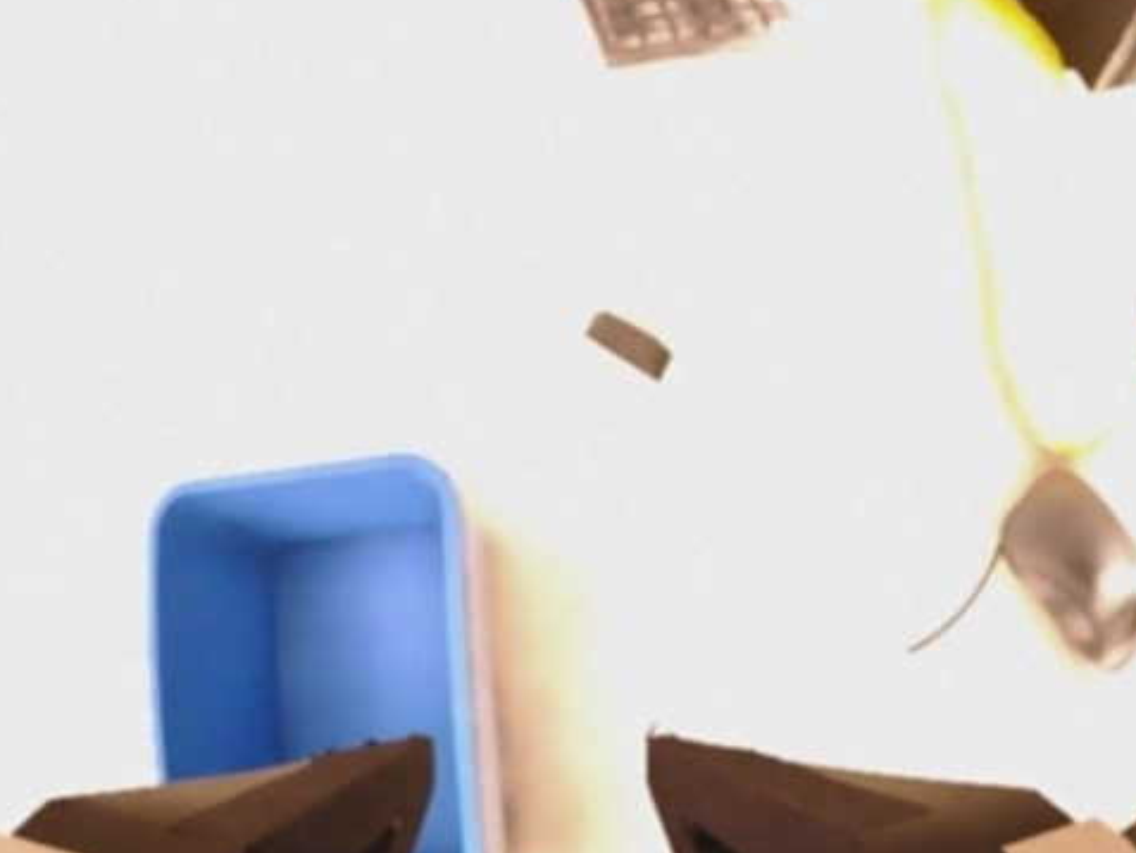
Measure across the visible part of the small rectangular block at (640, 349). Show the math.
Real size ≈ 4.0 cm
Edges: (590, 320), (668, 366)
Apparent size = √((668 − 590)² + (366 − 320)²) = 91 px
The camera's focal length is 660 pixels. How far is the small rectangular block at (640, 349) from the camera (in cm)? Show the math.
Depth = focal length × real size / apparent size = 660 × 4.0 / 91 = 29.0 cm
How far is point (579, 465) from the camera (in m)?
0.28
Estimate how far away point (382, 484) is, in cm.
22.7
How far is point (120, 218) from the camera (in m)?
0.38
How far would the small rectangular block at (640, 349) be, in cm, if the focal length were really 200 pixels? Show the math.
Depth = focal length × real size / apparent size = 200 × 4.0 / 91 = 8.8 cm
